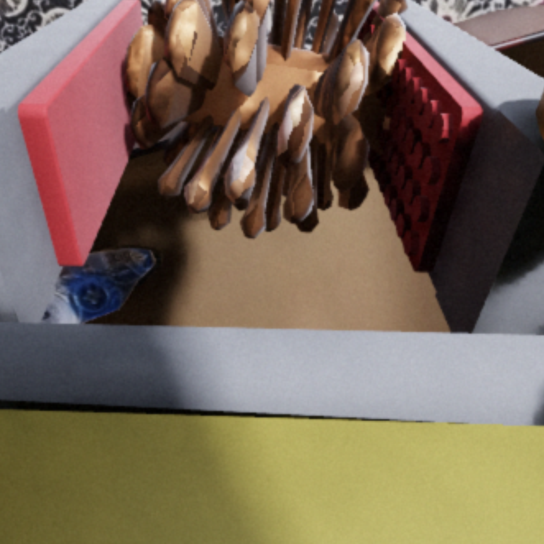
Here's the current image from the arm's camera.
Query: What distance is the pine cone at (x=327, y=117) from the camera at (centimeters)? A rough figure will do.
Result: The depth is 7 centimeters.
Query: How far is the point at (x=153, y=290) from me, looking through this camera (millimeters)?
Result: Looks like 274 millimeters.
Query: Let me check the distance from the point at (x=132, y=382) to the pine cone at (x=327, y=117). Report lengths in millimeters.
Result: It's about 61 millimeters.
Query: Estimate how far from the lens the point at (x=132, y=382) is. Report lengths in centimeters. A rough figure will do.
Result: That's 2 centimeters.
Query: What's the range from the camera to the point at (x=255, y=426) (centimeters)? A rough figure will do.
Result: The point at (x=255, y=426) sits about 2 centimeters away.
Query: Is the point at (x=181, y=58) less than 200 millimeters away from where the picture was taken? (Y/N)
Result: Y.
